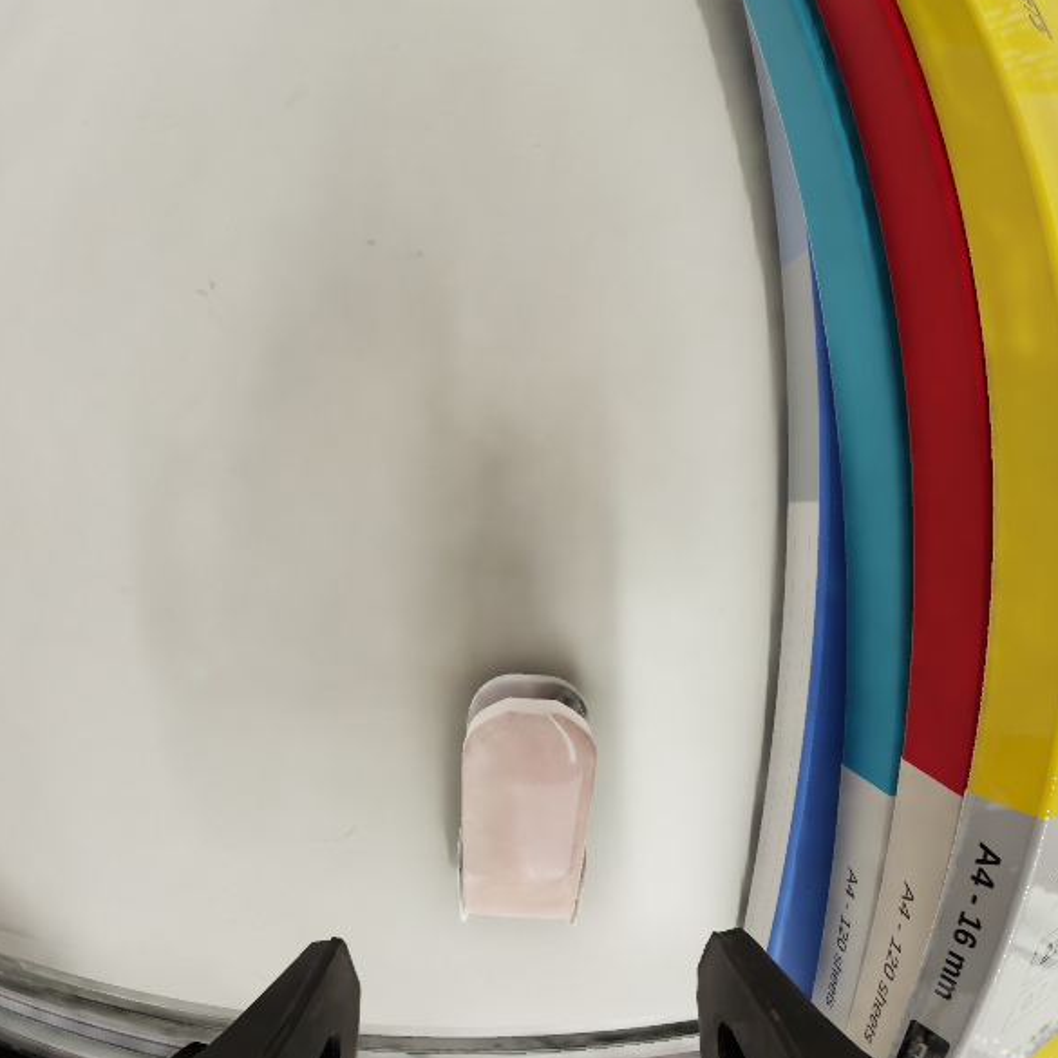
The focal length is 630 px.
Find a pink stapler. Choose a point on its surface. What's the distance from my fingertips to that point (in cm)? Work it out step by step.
Where the fingertips would meet: at (521, 972), depth: about 8.9 cm
Pink stapler: at (521, 845), depth: about 11.4 cm
Forward = object depth - fingertip depth = 11.4 - 8.9 = 2.5 cm
Right of the fingertips: about -0.1 cm
Down from the fingertips: about -1.3 cm
Straight-line distance = sqrt(forward^2 + right^2 + down^2) = sqrt(2.5^2 + (-0.1)^2 + (-1.3)^2) = 2.8 cm
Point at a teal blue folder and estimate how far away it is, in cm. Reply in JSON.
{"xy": [878, 491], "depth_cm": 10.6}
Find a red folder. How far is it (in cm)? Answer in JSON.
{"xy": [966, 576], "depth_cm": 8.5}
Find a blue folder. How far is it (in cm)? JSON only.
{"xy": [814, 462], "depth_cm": 12.2}
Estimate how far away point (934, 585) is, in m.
0.09
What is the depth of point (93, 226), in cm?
12.2
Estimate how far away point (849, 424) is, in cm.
11.2
